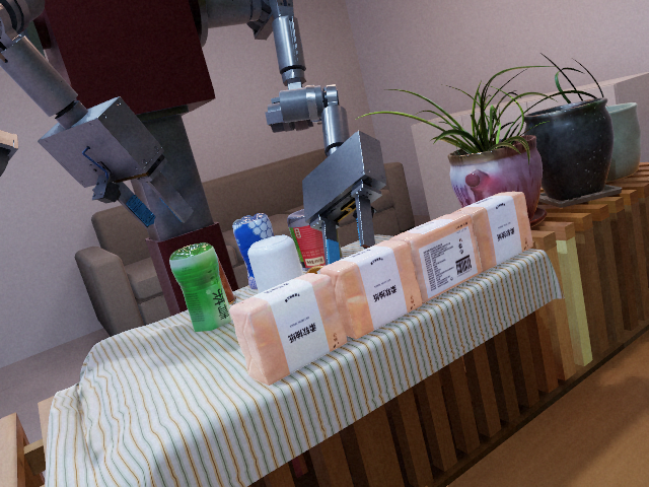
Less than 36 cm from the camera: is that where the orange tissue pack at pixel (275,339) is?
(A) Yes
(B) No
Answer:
B
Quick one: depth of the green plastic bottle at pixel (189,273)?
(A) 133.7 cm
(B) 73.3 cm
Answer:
B
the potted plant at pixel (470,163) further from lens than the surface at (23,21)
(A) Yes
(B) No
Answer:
A
